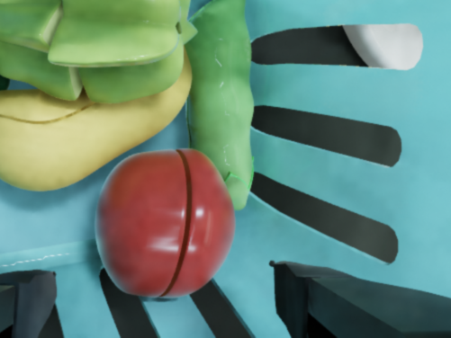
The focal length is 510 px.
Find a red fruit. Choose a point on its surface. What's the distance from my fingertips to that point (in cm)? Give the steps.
Where the fingertips would meet: at (162, 270), depth: about 15.6 cm
Red fruit: at (156, 215), depth: about 16.6 cm
Ahead = object depth - fingertip depth = 16.6 - 15.6 = 1.0 cm
Right of the fingertips: about -0.2 cm
Down from the fingertips: about -1.6 cm
Distance = sqrt(ahead^2 + right^2 + down^2) = sqrt(1.0^2 + (-0.2)^2 + (-1.6)^2) = 1.9 cm
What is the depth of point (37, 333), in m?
0.140
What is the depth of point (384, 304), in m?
0.098
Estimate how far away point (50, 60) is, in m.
0.141
